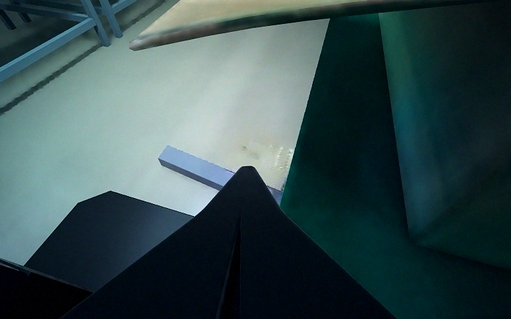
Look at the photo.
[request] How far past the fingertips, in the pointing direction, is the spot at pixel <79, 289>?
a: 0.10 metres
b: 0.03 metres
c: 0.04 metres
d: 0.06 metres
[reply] a
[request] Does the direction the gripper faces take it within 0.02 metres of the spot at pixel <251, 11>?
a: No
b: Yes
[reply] a
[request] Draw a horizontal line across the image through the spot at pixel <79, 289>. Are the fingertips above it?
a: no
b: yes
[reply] b
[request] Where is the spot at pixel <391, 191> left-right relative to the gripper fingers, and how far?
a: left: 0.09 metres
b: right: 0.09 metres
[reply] b
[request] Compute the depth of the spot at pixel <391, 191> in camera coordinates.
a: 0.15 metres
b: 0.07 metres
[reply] a
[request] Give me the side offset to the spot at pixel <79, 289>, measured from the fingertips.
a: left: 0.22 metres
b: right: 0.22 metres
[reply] a
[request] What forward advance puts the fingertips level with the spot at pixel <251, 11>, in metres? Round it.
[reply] 0.02 metres
